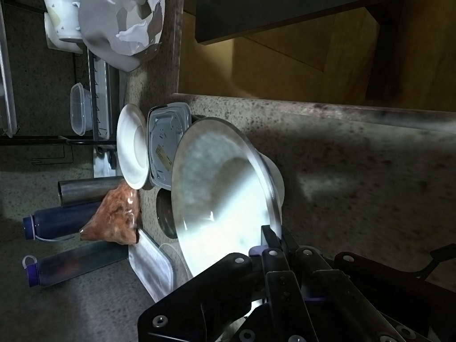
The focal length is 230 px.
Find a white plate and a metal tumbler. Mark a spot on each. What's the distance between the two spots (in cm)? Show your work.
White plate: pixel (126, 150), depth ≈ 68.1 cm
Metal tumbler: pixel (86, 187), depth ≈ 70.0 cm
Difference across the image ≈ 17.2 cm
Depth difference = 70.0 - 68.1 = 1.9 cm
Total distance = sqrt(difference across the image^2 + depth difference^2) = sqrt(17.2^2 + 1.9^2) = 17.3 cm
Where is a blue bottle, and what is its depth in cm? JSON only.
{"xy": [85, 255], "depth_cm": 73.0}
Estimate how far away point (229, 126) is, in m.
0.177
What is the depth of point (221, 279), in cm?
9.8
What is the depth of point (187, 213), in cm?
28.4
